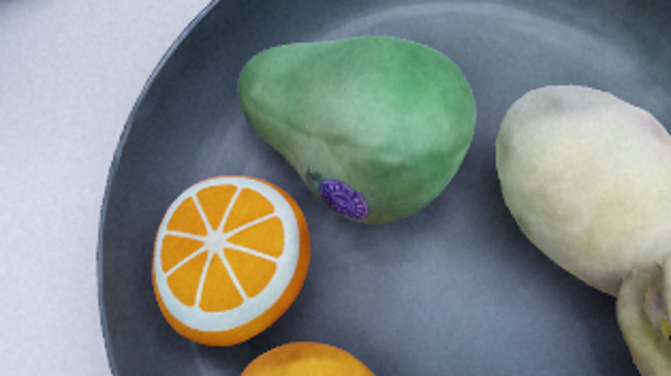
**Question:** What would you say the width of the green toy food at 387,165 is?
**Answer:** Approx. 68 mm

